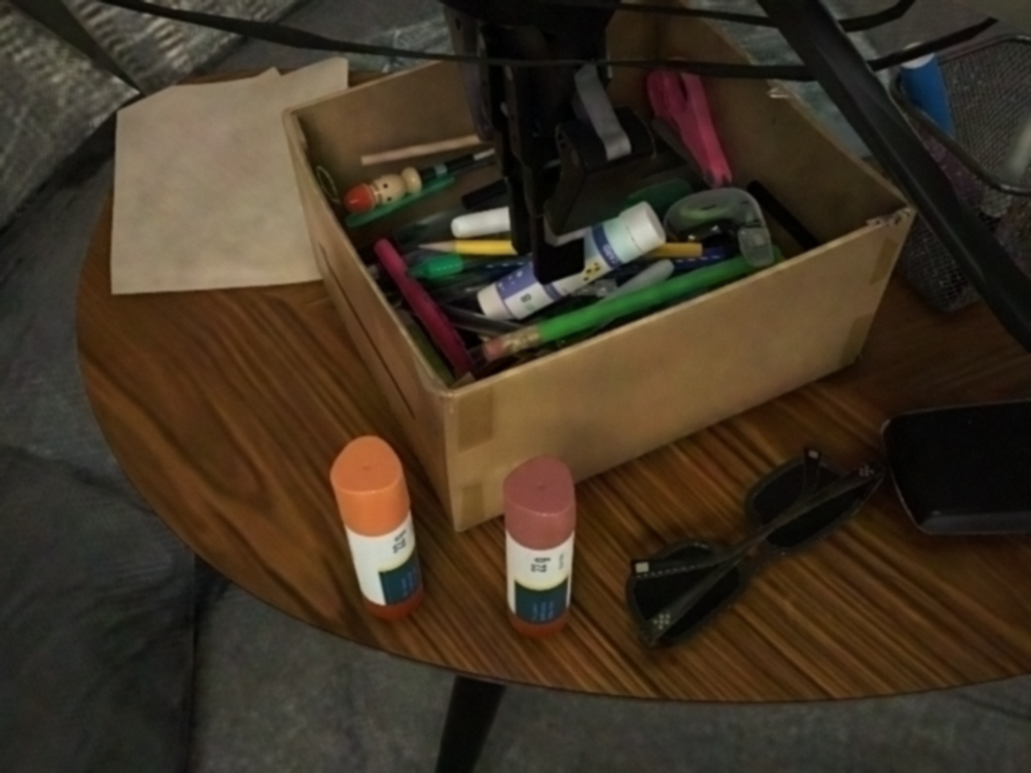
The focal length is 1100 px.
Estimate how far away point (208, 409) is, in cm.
55.6
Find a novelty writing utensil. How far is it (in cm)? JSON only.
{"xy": [359, 199], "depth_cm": 55.2}
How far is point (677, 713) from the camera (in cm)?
92.5
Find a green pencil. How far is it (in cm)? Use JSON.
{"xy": [572, 322], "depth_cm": 49.8}
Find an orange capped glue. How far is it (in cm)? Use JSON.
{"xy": [377, 558], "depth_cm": 44.1}
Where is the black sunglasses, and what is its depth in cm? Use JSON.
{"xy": [818, 498], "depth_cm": 48.8}
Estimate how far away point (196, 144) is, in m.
0.677
